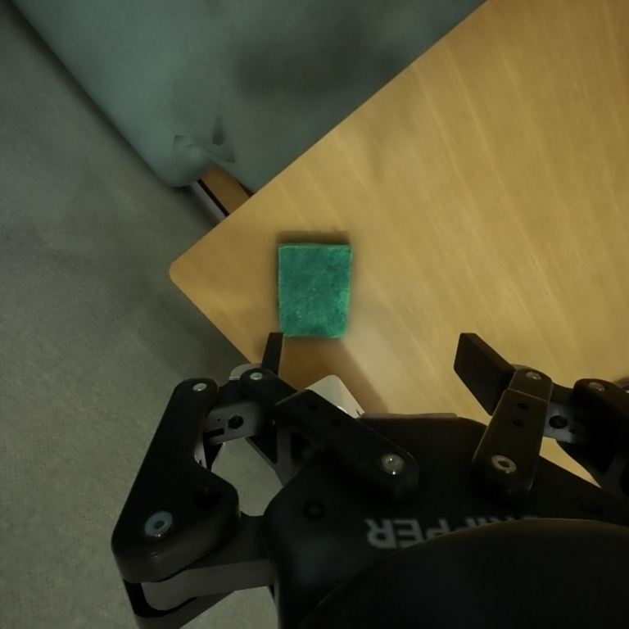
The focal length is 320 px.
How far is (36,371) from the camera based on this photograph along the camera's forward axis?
23.9 cm

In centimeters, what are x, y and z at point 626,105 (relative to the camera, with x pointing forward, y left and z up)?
(24.6, -23.6, 15.9)

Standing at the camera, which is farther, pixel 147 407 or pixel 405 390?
pixel 405 390

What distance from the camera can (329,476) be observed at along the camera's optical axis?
0.078 metres

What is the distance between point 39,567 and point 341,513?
0.221 metres

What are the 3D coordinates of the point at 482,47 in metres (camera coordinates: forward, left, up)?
(0.230, -0.119, 0.189)

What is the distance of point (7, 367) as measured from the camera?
0.739ft

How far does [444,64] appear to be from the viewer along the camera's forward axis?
0.233 meters

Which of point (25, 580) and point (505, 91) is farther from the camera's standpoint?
point (505, 91)

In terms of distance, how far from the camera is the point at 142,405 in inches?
11.77

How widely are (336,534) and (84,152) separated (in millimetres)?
565

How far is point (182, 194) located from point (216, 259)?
17.80 inches

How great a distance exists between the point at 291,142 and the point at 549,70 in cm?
37.7

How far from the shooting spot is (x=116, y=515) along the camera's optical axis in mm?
231

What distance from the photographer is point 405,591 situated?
39mm

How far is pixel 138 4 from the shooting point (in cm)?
45.6

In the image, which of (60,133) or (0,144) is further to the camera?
(60,133)
